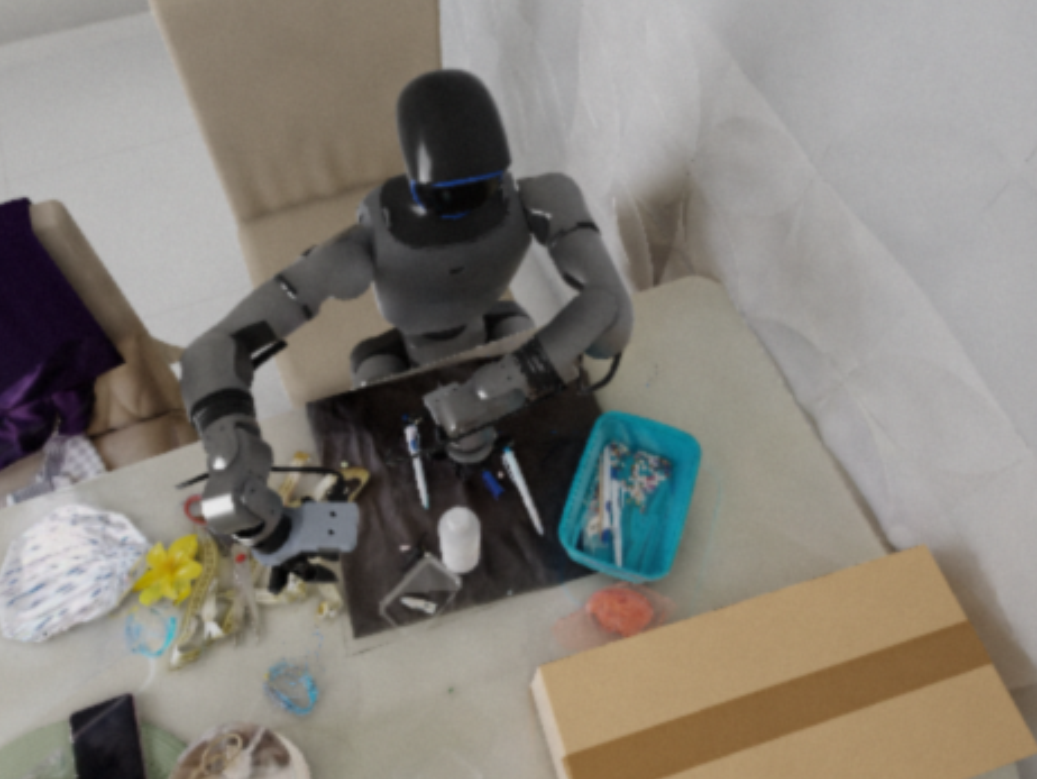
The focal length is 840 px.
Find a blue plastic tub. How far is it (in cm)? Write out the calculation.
Pixel: (649, 555)
Edges: (575, 478), (686, 515)
Apparent size = √((686 - 575)² + (515 - 478)²) = 117 px
Real size ≈ 14.9 cm
Distance = focal length × real size / apparent size = 840 × 14.9 / 117 = 107.0 cm
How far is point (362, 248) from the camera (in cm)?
100.4
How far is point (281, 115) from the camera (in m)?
1.578
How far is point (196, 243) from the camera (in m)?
2.312
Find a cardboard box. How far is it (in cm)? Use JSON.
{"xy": [739, 710], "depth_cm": 89.1}
